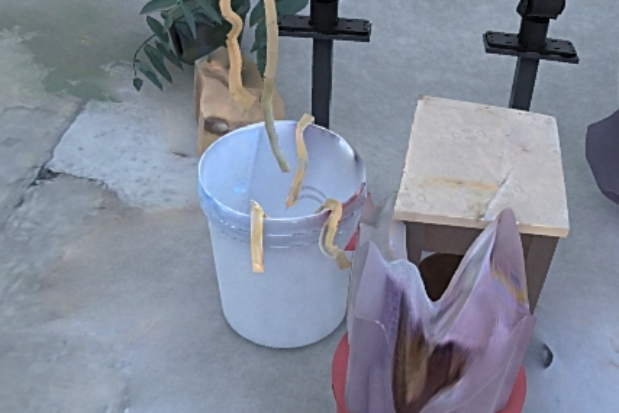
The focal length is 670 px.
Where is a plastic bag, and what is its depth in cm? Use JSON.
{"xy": [482, 328], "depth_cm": 82.7}
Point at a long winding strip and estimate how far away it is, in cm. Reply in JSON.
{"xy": [241, 99], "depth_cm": 119.3}
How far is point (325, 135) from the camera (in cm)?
129.4
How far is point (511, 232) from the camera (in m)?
0.897
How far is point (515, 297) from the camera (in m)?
0.843
